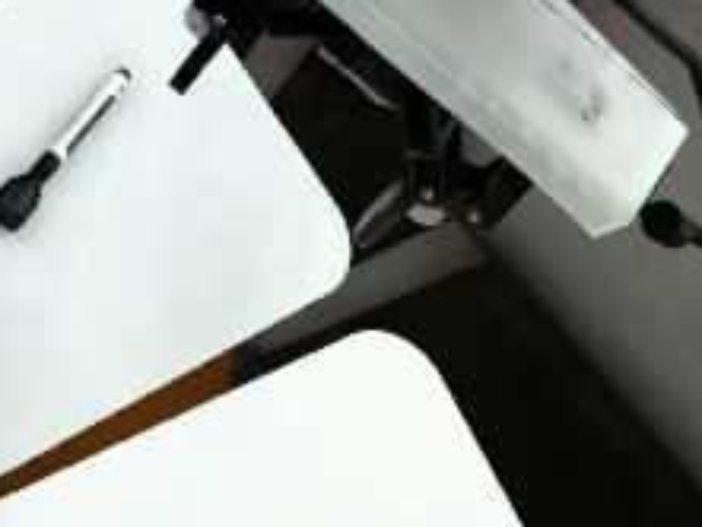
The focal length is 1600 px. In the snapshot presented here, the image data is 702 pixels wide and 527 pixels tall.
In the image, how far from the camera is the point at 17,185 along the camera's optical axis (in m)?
0.739

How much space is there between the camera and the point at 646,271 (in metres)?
1.304

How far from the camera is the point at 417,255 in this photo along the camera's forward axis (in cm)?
148.7

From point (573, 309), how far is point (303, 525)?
584mm

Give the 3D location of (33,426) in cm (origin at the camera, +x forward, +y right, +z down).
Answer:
(70.2, -14.1, 7.3)

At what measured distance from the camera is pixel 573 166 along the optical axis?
450 mm

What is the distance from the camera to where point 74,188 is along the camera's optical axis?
77.2 centimetres

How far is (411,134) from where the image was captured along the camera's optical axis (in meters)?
0.573

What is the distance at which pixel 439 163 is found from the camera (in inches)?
22.94

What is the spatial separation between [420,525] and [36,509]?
0.212 meters

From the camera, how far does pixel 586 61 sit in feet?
1.511

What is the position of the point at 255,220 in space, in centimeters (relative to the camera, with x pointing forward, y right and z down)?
(83.3, -5.0, -2.2)

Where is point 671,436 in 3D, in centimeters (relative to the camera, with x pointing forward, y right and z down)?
(132.2, 25.8, 14.0)

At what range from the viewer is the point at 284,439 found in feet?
2.564
